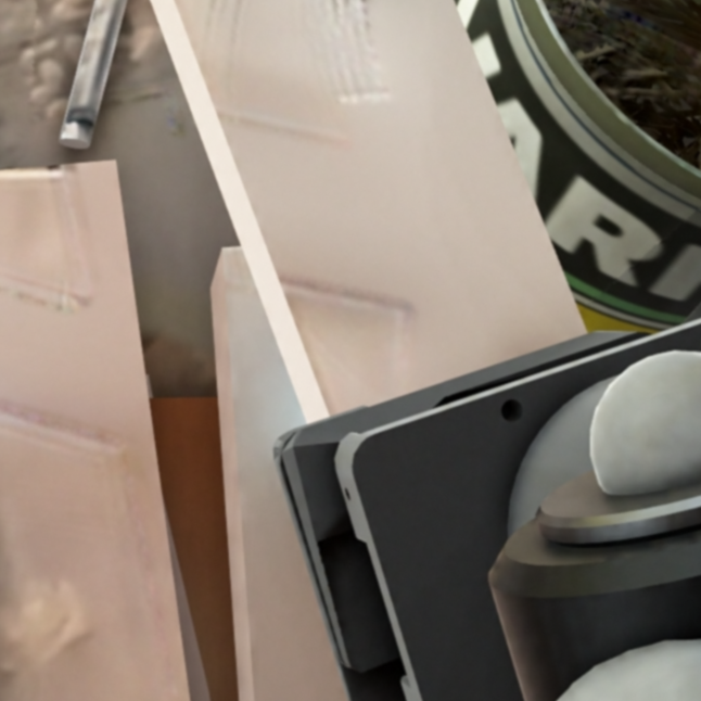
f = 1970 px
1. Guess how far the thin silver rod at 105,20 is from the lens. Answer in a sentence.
Its depth is about 66.1 cm.
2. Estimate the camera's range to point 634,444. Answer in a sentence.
Its depth is about 24.4 cm.
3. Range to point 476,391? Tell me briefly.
35.5 cm.
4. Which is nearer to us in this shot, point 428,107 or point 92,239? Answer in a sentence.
Point 428,107 is in front.
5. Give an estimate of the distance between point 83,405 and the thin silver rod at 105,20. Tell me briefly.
About 15.1 cm.
